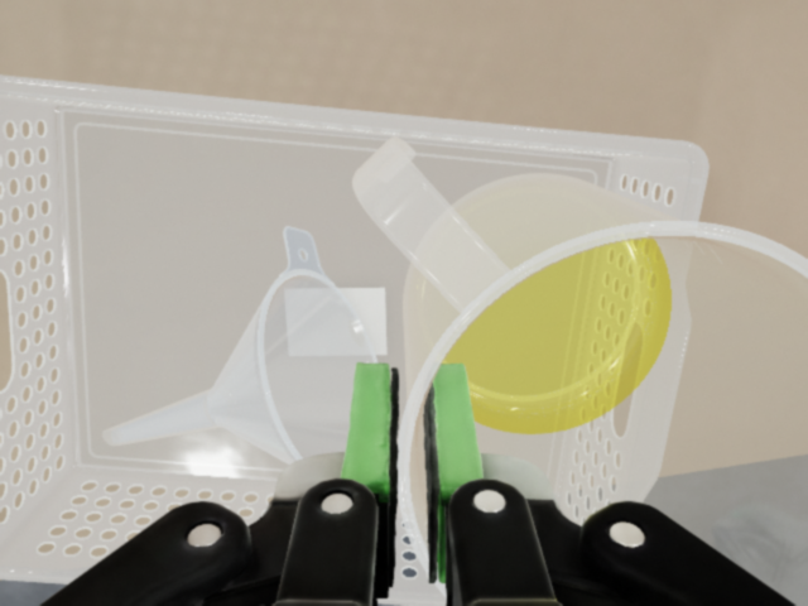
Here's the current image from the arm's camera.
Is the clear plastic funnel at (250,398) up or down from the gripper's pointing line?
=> down
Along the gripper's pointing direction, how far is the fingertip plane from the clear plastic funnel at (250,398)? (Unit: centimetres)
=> 10.7
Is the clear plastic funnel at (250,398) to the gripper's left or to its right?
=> left
